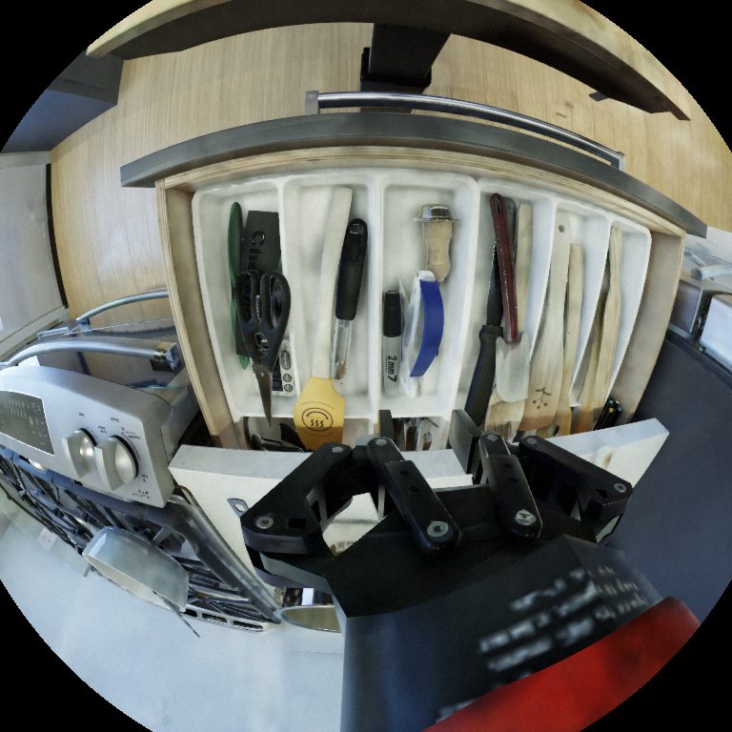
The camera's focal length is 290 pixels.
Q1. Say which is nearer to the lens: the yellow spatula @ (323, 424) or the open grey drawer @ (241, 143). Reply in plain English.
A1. The open grey drawer.

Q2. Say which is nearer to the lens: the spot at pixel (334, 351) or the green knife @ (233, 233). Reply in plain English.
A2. The green knife @ (233, 233).

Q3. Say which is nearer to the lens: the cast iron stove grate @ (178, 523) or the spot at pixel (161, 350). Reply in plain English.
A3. The cast iron stove grate @ (178, 523).

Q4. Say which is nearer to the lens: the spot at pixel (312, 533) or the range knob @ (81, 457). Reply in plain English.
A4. The spot at pixel (312, 533).

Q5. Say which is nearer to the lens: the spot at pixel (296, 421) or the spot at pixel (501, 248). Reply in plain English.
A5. The spot at pixel (501, 248).

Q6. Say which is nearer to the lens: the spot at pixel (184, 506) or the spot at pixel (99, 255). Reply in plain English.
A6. The spot at pixel (184, 506).

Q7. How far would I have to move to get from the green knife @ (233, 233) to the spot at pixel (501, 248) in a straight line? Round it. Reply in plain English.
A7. I get 29 cm.

